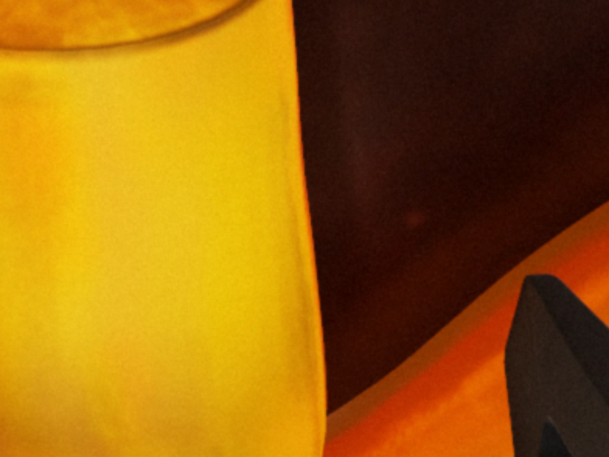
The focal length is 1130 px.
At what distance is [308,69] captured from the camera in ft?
0.492

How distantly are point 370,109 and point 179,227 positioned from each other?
0.055 m

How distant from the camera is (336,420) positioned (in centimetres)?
18.2

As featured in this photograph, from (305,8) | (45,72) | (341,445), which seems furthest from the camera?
(341,445)

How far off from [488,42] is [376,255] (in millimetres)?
41

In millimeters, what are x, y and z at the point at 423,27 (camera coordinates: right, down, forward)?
(15, -26, 147)

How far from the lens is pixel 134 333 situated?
0.367 feet

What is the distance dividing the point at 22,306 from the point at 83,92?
2.5 cm

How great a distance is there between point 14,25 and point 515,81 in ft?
0.260

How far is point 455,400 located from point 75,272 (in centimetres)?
6.8

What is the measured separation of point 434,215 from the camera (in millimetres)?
171

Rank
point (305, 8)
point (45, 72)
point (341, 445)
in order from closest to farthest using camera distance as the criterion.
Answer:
point (45, 72)
point (305, 8)
point (341, 445)

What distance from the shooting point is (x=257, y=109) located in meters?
0.107

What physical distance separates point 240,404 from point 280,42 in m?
0.041

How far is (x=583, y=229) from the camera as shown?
0.154 metres

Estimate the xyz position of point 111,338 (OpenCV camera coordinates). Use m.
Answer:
(-0.019, 0.011, 0.112)

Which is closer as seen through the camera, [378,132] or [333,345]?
[378,132]

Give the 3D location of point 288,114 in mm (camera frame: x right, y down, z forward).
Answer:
(-2, -12, 114)

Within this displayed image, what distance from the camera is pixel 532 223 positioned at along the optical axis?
174 millimetres

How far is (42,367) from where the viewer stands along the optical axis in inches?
4.46

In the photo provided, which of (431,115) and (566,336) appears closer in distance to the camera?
(566,336)

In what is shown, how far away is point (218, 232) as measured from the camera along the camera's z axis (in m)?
0.110
